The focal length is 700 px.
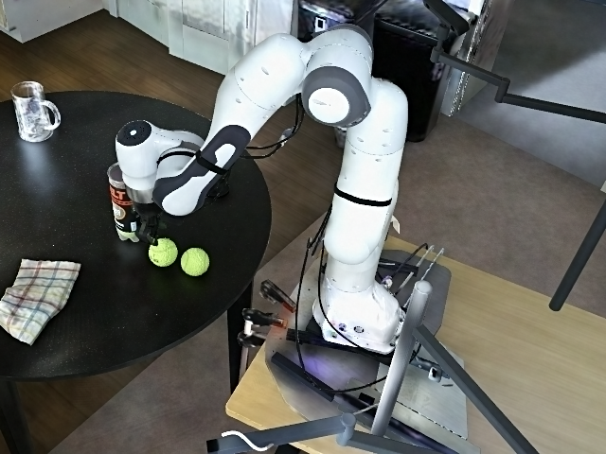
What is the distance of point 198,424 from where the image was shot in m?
2.264

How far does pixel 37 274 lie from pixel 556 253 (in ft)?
7.086

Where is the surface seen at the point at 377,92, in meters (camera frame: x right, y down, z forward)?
(0.128, -0.233, 1.209)

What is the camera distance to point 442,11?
5.694 ft

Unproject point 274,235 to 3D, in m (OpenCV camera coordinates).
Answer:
(-0.120, 0.033, 2.904)

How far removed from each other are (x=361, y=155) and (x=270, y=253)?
1.599 metres

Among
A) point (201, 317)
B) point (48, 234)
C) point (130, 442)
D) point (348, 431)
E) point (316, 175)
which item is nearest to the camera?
point (348, 431)

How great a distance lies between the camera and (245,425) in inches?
89.68

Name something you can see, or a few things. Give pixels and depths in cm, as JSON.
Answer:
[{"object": "clear glass container", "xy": [37, 129], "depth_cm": 198.6}, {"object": "white checkered cloth", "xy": [33, 312], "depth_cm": 155.1}, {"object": "tennis ball", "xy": [169, 251], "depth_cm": 166.4}]

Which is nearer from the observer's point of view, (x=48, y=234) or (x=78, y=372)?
(x=78, y=372)

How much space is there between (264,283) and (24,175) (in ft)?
2.472

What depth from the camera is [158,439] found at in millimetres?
2215

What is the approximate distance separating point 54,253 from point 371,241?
2.745ft

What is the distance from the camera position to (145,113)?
2158 millimetres

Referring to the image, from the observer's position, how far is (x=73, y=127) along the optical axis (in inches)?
81.75

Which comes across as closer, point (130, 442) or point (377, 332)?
point (377, 332)

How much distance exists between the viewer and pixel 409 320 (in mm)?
1203

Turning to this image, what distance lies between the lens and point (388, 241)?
1.902 metres
